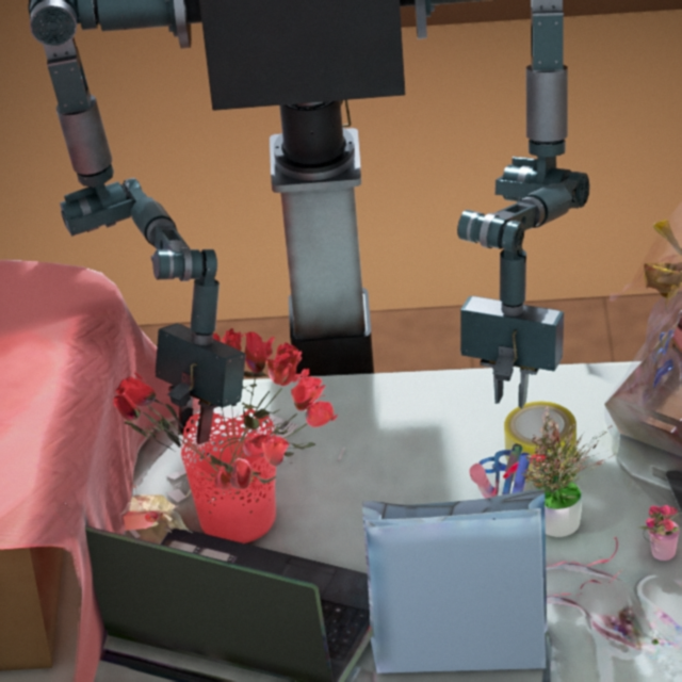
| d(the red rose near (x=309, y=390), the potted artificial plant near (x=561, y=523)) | 1.5 feet |
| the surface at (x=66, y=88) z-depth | 14.2 feet |
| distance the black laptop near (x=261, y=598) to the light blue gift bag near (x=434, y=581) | 0.8 feet |
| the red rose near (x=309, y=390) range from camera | 13.9 feet |
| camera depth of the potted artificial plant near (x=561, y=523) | 14.0 feet |
